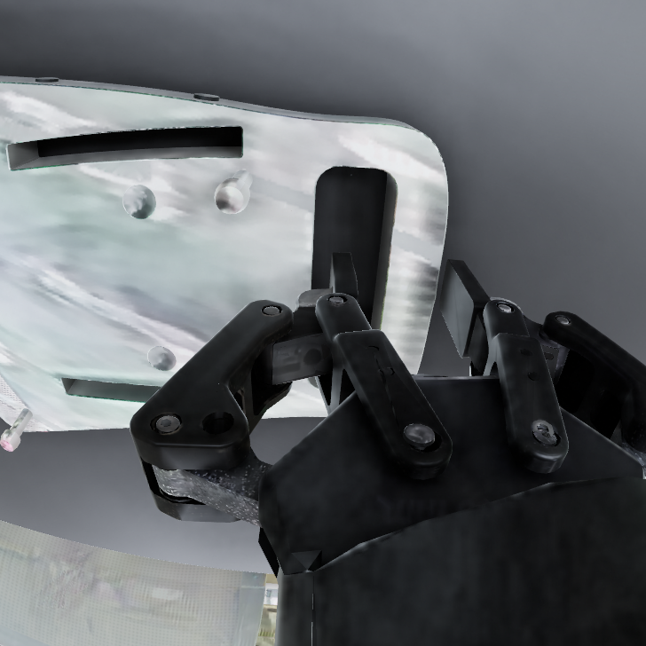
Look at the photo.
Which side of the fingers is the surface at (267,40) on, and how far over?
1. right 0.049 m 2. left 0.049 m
2. left 0.049 m

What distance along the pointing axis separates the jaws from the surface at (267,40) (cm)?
1.5 cm.

